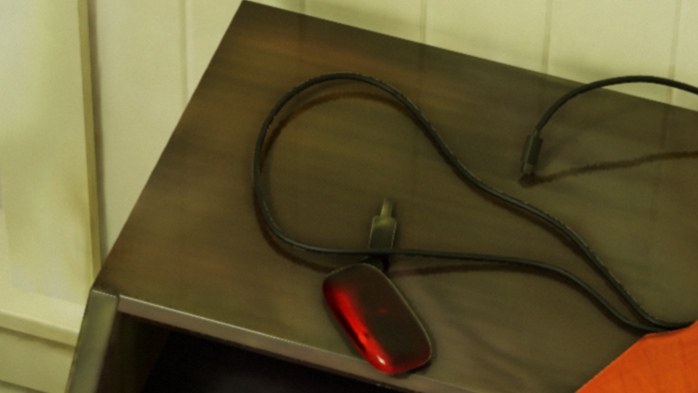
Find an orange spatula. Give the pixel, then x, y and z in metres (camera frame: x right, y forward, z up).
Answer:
(634, 389), at (0.168, 2.100, -0.113)

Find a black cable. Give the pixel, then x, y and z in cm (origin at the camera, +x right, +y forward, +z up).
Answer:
(582, 245), at (14.2, 217.8, -3.0)

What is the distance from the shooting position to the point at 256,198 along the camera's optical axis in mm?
2196

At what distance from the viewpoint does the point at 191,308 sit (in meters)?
2.144

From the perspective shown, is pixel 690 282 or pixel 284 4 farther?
pixel 284 4

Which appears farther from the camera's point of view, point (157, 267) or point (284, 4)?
point (284, 4)

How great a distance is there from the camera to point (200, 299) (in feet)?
7.050

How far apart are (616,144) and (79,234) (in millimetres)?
481

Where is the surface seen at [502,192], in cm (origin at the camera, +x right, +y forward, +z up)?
(9.5, 221.6, 0.3)

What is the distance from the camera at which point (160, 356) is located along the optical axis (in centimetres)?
227.4

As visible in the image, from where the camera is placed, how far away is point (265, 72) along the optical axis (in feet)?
7.498

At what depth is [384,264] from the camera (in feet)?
7.117

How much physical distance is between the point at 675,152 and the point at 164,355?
0.349m

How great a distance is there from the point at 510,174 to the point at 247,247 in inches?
6.88

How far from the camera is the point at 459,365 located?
2.117 metres

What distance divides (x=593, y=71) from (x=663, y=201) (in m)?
0.129

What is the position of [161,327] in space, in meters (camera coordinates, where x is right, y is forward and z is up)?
(-0.119, 2.262, -0.083)

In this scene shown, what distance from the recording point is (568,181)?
7.297 ft
